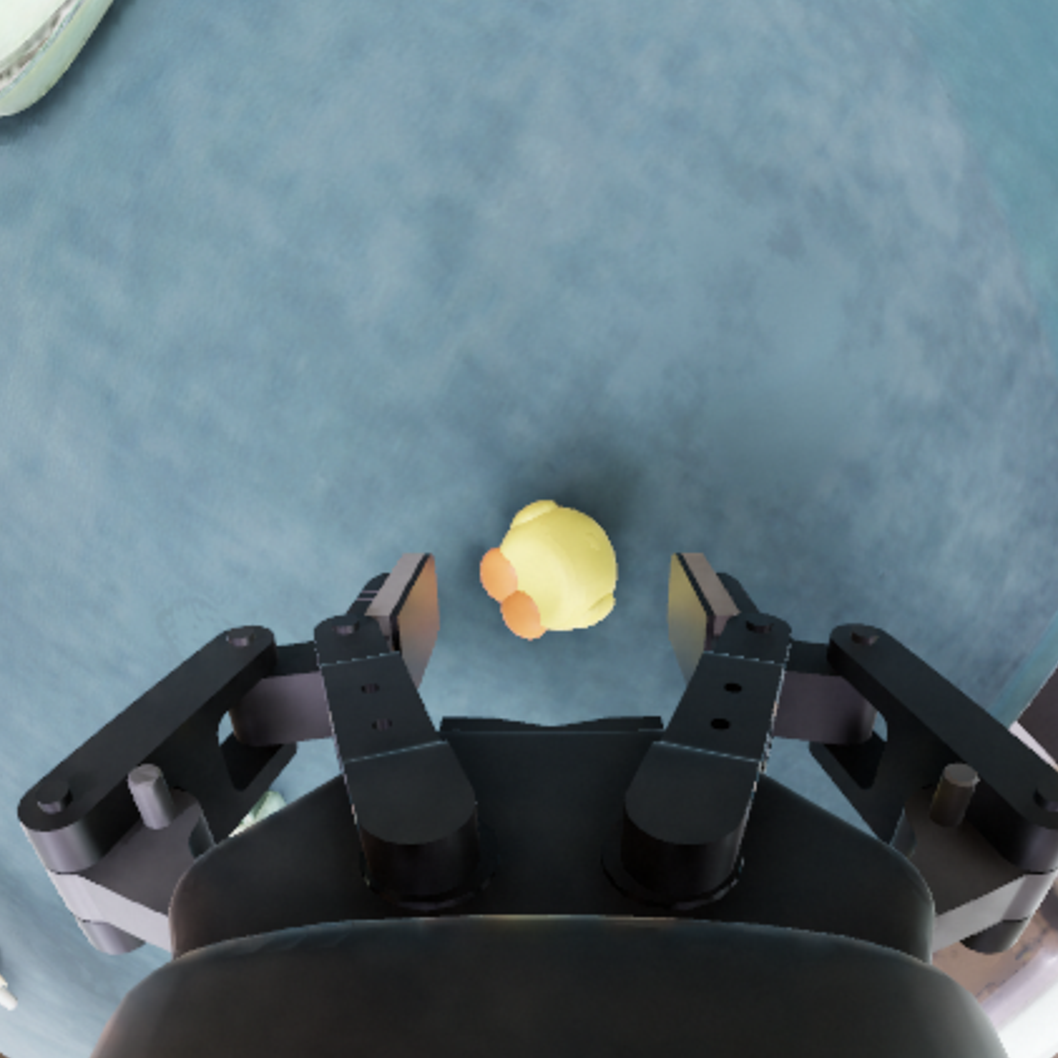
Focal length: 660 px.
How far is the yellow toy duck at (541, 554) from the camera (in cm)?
17.0
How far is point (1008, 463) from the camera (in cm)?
17.8
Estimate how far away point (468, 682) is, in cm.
20.1
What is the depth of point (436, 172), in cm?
15.5
